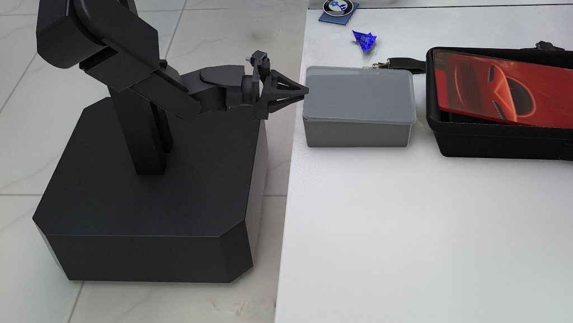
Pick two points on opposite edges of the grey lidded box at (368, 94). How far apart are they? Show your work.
Actual size ≈ 19.4 cm
Endpoints: (308, 92), (414, 97)
Size in pixels = √((414 − 308)² + (97 − 92)²) = 106 px
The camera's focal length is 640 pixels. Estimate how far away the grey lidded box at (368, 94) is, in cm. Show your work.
Depth = focal length × actual size ÷ size in pixels = 640 × 19.4 ÷ 106 = 117.1 cm
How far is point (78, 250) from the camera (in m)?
1.775
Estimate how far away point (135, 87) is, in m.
1.060
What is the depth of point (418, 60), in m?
1.374
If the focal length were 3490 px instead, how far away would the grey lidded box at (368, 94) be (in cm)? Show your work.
Depth = focal length × actual size ÷ size in pixels = 3490 × 19.4 ÷ 106 = 638.7 cm
